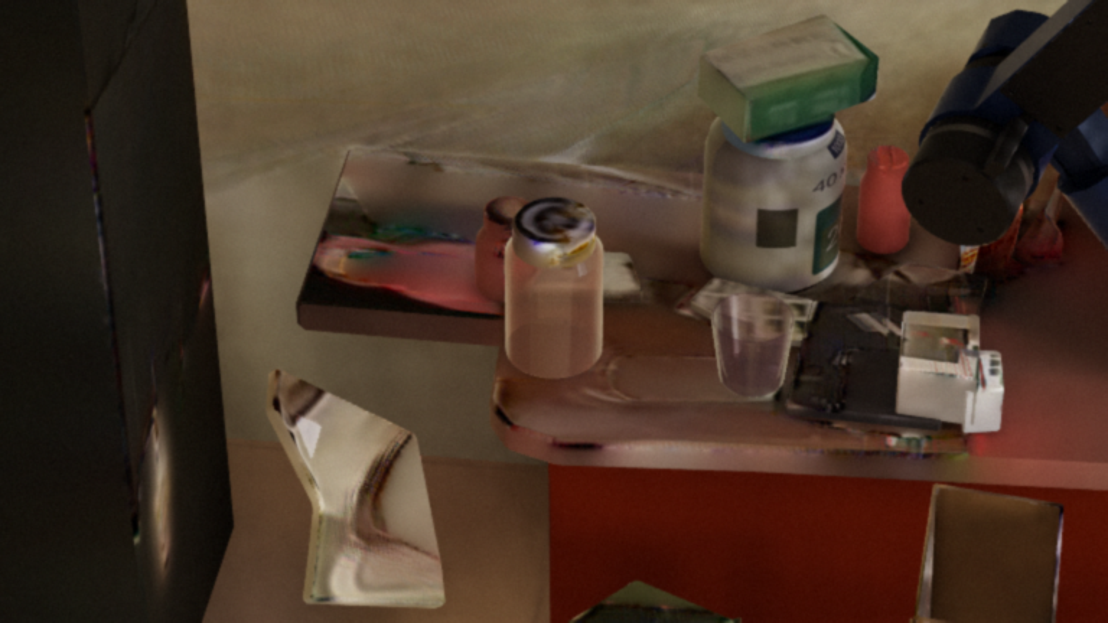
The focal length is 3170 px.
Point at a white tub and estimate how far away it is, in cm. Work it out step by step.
Location: (797, 250)
Opposite edges: (702, 200), (842, 207)
Apparent size = sqrt((842 - 702)^2 + (207 - 200)^2) = 140 px
Actual size ≈ 12.5 cm
Distance = focal length * actual size / apparent size = 3170 * 12.5 / 140 = 283.0 cm
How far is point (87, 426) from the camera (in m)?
2.726
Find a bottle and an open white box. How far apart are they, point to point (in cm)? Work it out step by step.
Bottle: pixel (572, 296), depth ≈ 270.5 cm
Open white box: pixel (929, 382), depth ≈ 267.7 cm
Gap in the image plane ≈ 31.1 cm
Depth gap = 270.5 - 267.7 = 2.8 cm
Distance = sqrt(gap in the image plane^2 + depth gap^2) = sqrt(31.1^2 + 2.8^2) = 31.2 cm
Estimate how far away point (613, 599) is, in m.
2.787
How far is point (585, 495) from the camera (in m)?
2.849
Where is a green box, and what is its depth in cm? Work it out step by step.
Location: (797, 68)
Opposite edges: (707, 104), (869, 50)
Apparent size = sqrt((869 - 707)^2 + (104 - 50)^2) = 171 px
Actual size ≈ 15.2 cm
Distance = focal length * actual size / apparent size = 3170 * 15.2 / 171 = 281.8 cm
